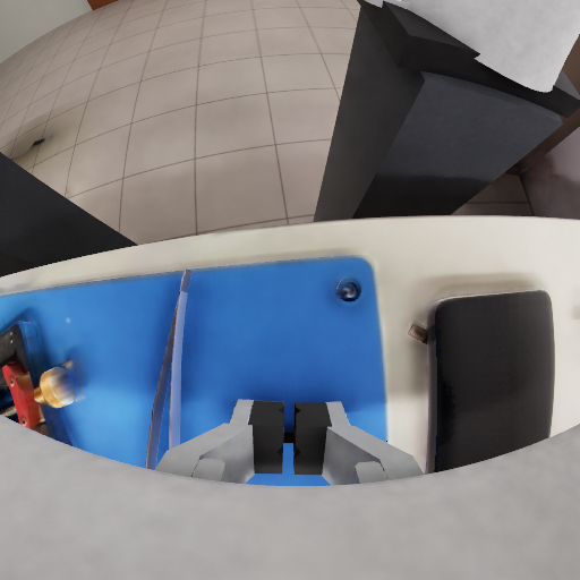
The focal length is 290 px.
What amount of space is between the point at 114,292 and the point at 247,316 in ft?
0.175

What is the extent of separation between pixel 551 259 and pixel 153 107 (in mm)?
1446

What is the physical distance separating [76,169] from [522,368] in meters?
1.496

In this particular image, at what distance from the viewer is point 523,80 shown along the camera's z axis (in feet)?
0.319

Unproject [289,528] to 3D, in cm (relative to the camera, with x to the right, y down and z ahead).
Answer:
(0.0, 3.0, 2.7)

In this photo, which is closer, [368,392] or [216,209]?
[368,392]

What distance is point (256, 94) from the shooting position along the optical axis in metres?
1.035

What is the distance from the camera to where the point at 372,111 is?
207 millimetres

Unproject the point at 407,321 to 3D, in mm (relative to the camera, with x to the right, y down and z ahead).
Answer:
(42, 11, 97)

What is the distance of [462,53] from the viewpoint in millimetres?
100

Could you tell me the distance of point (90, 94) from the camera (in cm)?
103.7

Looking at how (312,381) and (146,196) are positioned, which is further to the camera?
(146,196)

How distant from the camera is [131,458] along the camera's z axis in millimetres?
86

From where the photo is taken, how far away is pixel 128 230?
92.4 cm

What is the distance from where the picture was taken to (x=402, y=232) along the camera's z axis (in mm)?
102

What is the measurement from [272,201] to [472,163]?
2.654 feet

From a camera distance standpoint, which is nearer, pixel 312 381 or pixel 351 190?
pixel 312 381
